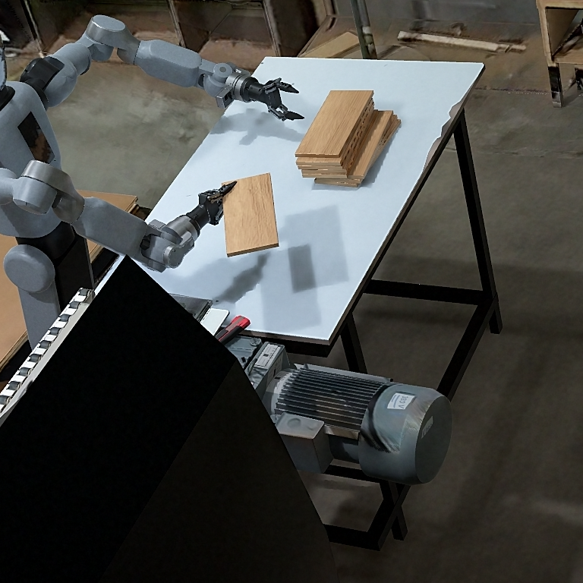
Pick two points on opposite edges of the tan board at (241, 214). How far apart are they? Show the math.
True span ~ 12.7 cm
Edge pixels: (224, 217), (274, 211)
Span in pixels = sqrt((274 - 224)**2 + (217 - 211)**2) = 50 px
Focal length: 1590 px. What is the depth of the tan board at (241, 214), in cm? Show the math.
Distance = focal length * true span / span in pixels = 1590 * 12.7 / 50 = 403.9 cm
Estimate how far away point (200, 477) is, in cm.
292.6
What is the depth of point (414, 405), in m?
3.442
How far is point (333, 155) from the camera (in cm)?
417.4
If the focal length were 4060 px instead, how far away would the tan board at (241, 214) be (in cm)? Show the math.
Distance = focal length * true span / span in pixels = 4060 * 12.7 / 50 = 1031.2 cm
